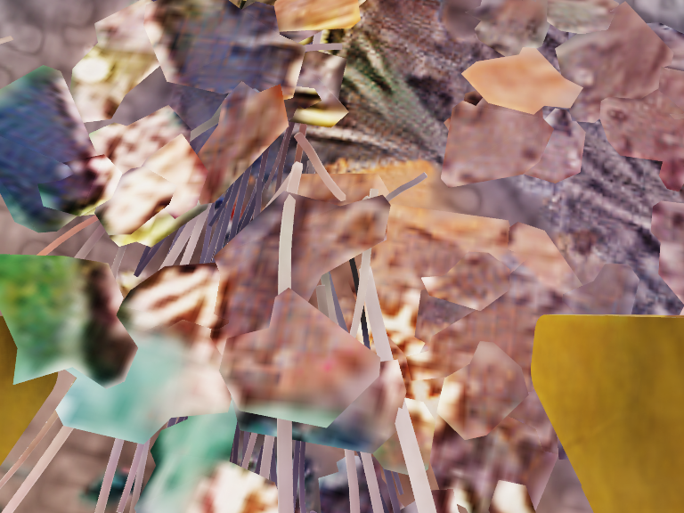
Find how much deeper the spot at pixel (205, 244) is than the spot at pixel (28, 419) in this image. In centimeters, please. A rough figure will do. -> Approximately 4 cm
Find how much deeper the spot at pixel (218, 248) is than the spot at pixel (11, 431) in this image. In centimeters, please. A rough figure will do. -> Approximately 4 cm
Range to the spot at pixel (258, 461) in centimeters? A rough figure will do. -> Approximately 11 cm
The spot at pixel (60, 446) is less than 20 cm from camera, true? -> Yep
